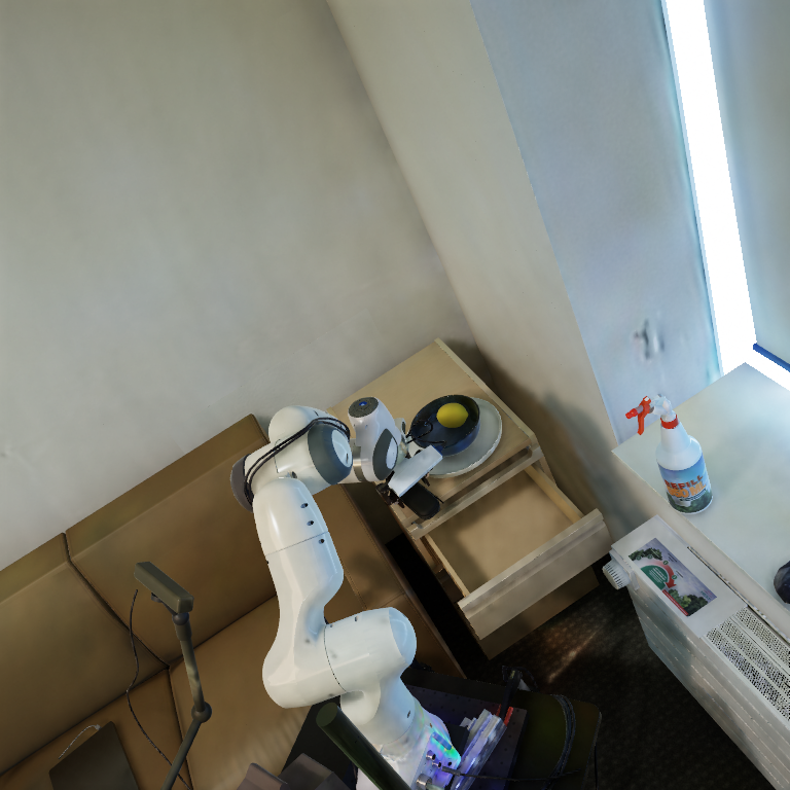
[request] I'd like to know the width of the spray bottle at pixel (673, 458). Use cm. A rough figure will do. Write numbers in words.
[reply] Eight centimetres.
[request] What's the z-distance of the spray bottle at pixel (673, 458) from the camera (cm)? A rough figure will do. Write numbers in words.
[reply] One hundred seventy centimetres.
